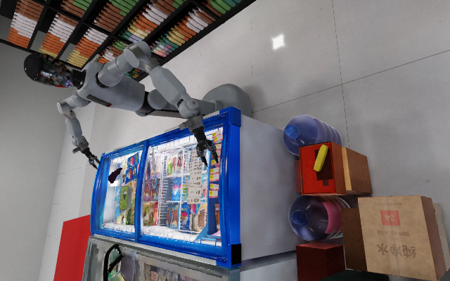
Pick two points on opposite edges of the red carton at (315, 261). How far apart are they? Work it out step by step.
True span ≈ 29.8 cm
Edge pixels: (296, 262), (344, 260)
Apparent span = √((344 - 296)² + (262 - 260)²) = 48 px
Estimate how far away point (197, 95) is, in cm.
301.2
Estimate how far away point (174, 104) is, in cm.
125.2
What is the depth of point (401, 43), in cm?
156.5
